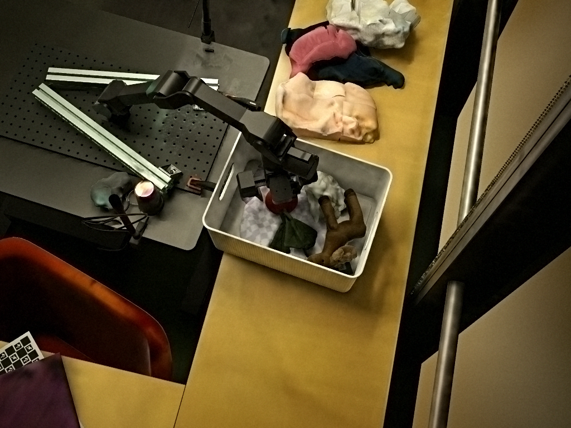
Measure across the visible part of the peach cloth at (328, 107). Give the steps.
True size ≈ 27.1 cm
Opposite edges: (275, 101), (376, 113)
Size in pixels = √((376 − 275)² + (113 − 101)²) = 102 px
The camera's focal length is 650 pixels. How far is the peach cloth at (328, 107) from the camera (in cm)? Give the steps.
Depth = focal length × true size / size in pixels = 650 × 27.1 / 102 = 172.7 cm
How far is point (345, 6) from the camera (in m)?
1.805
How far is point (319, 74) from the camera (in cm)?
179.3
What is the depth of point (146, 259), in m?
2.390
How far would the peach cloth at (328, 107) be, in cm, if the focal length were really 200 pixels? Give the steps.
Depth = focal length × true size / size in pixels = 200 × 27.1 / 102 = 53.1 cm
